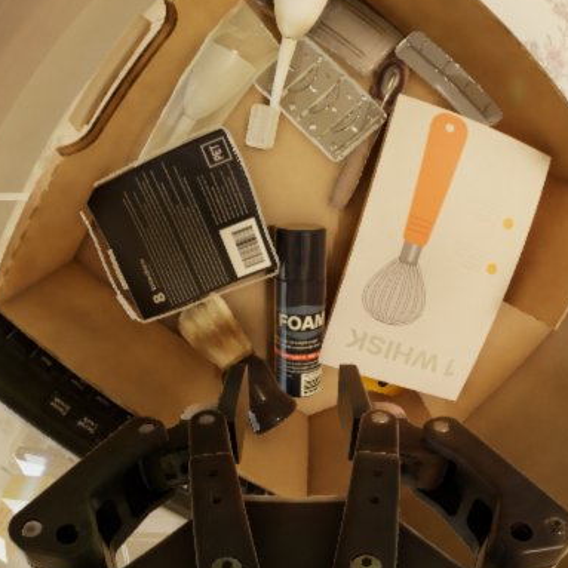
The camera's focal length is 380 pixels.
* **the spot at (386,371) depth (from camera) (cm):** 26
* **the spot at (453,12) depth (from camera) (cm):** 16
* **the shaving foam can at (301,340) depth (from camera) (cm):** 26
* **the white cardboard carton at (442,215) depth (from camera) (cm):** 23
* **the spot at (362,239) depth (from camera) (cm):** 24
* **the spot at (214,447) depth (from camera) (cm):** 10
